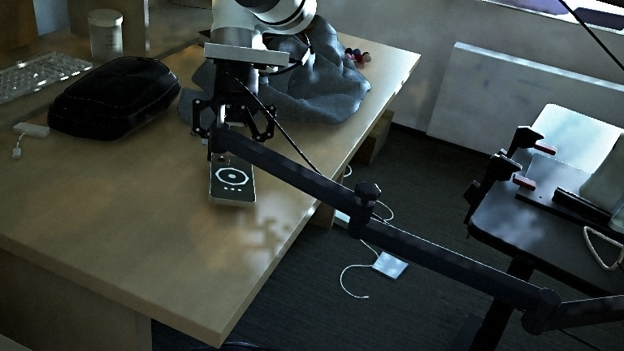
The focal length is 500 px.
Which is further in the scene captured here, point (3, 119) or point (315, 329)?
point (315, 329)

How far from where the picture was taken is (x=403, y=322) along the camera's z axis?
63.02 inches

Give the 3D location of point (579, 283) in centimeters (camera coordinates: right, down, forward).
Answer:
(39.9, 16.2, 74.0)

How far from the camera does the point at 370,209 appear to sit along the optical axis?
57.7cm

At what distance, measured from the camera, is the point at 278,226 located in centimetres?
78.1

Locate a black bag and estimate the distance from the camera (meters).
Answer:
[98, 93], 0.909 meters

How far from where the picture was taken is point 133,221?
0.74 meters

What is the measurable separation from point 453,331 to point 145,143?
116.6 centimetres

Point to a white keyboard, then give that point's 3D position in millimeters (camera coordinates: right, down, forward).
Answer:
(46,69), at (-564, -225, 1055)

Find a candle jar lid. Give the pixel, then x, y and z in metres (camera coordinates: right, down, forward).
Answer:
[106,21], at (-0.451, -0.339, 1.092)

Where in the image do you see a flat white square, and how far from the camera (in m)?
(382,265), 1.796 m

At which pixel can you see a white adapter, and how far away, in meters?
[40,132], 0.880 meters

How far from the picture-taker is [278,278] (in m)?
1.68

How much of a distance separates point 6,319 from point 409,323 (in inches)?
45.24

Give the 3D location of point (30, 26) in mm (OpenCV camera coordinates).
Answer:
(-656, -347, 1156)

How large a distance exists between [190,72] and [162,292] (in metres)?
0.70

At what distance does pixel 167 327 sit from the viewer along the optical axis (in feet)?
4.77

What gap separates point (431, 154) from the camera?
8.349ft

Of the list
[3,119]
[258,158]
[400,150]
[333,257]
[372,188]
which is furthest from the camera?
[400,150]

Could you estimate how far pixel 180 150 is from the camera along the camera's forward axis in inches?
36.11

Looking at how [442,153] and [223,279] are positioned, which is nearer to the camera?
[223,279]

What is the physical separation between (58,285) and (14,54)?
0.65 metres
